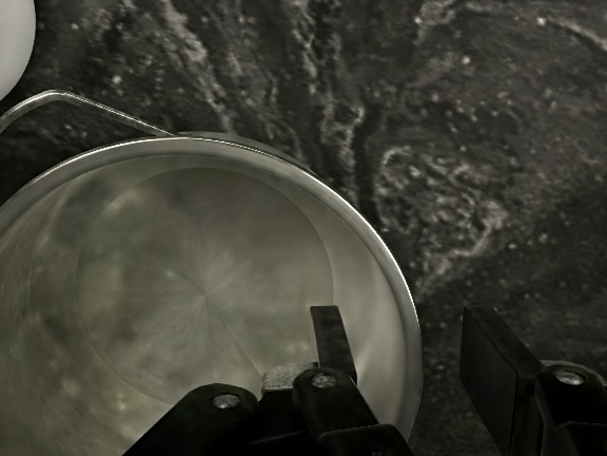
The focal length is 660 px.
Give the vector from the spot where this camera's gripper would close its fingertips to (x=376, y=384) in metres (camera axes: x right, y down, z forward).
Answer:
(-0.003, 0.018, 0.023)

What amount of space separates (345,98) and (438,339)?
8.8 centimetres

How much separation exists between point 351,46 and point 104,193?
90 millimetres

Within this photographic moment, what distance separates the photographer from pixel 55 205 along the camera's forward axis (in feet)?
0.647

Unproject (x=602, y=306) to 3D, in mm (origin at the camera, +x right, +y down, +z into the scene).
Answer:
(102, 27, 228)

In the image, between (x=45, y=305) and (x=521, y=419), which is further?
(x=45, y=305)

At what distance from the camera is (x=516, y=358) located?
140mm

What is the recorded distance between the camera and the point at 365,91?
0.671ft

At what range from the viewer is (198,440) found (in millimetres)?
105

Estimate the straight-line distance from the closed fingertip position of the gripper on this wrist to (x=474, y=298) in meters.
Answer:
0.063

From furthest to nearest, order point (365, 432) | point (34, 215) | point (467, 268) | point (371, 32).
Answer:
point (467, 268), point (371, 32), point (34, 215), point (365, 432)

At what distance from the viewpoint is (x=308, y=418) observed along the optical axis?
11.2 cm

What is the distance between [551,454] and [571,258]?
0.405 feet

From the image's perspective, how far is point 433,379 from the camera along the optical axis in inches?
9.15

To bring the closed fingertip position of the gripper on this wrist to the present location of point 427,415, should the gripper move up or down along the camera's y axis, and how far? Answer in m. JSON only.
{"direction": "down", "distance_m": 0.038}

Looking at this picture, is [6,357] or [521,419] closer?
[521,419]

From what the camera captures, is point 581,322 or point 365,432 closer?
point 365,432

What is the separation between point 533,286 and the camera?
225 mm

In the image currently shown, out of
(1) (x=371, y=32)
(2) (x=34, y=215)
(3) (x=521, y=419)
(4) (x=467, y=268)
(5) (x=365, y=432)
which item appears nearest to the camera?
(5) (x=365, y=432)

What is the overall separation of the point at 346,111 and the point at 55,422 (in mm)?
132

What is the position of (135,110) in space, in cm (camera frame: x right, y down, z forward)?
(-5.2, -3.6, 20.2)

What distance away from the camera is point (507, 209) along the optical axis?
0.713ft

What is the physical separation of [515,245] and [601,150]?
0.040 metres

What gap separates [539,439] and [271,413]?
0.169 feet

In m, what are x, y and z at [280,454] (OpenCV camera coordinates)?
(-0.004, 0.041, 0.118)

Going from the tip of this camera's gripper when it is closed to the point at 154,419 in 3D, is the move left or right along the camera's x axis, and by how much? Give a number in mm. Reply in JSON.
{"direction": "left", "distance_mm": 77}

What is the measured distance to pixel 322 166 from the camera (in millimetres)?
210
